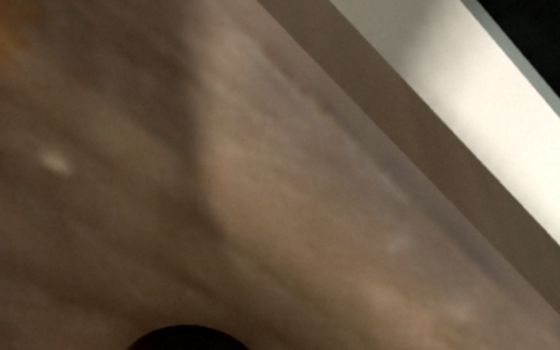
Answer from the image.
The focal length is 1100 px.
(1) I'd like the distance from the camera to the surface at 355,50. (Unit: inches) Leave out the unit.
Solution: 5.6
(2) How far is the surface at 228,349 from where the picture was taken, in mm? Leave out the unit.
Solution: 131
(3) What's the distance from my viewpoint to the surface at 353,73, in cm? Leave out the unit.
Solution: 13.1
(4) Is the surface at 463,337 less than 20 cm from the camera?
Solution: yes
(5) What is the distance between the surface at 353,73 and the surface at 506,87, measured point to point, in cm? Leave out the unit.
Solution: 81.3
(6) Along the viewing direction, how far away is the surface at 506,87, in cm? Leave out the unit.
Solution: 92.3
